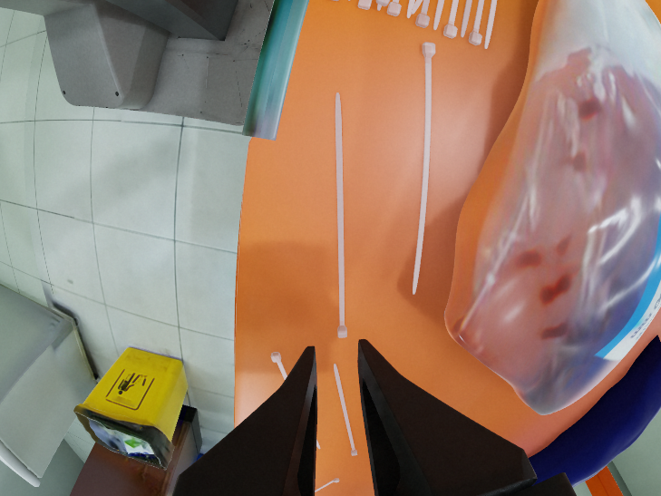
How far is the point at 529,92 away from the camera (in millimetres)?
79

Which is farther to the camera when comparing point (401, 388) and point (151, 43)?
point (151, 43)

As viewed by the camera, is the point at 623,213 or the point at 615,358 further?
the point at 615,358

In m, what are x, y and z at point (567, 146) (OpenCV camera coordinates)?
(0.074, -0.032, 0.068)

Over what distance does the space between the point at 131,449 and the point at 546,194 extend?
4.532ft

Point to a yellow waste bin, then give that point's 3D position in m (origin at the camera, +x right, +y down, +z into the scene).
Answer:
(123,397), at (-0.837, 0.599, 0.877)

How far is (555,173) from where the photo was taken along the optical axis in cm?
7.4

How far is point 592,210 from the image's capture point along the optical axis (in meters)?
0.066

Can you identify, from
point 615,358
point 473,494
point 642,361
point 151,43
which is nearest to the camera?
point 473,494

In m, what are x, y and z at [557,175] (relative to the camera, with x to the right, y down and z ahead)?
(0.073, -0.024, 0.073)

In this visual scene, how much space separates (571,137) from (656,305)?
85 millimetres

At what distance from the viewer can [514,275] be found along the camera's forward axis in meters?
0.083

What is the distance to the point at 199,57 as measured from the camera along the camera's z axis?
520 millimetres

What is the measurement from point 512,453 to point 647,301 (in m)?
0.097

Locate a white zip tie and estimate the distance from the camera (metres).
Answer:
[342, 328], 0.124 metres

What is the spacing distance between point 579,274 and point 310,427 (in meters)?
0.105

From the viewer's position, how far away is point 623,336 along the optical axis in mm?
76

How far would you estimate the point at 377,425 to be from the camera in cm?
8.4

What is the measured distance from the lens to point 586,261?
0.234 ft
